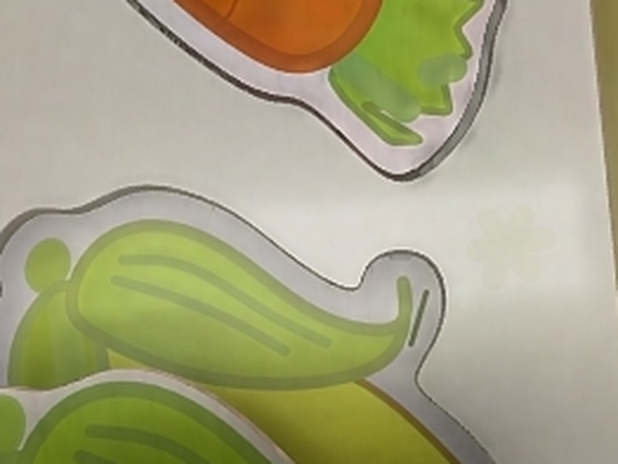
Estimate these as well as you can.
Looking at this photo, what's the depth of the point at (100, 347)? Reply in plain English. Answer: I'd say 12.1 cm.
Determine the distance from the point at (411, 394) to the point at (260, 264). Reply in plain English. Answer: I get 2.6 cm.
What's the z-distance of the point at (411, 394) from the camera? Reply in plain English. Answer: About 11.8 cm from the camera.
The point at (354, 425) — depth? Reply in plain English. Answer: About 11.8 cm.
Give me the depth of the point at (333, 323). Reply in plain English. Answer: 12.0 cm, roughly.
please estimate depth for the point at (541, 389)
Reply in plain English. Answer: Its depth is about 11.4 cm.
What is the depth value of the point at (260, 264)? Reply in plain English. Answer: The camera is 12.1 cm from the point at (260, 264).
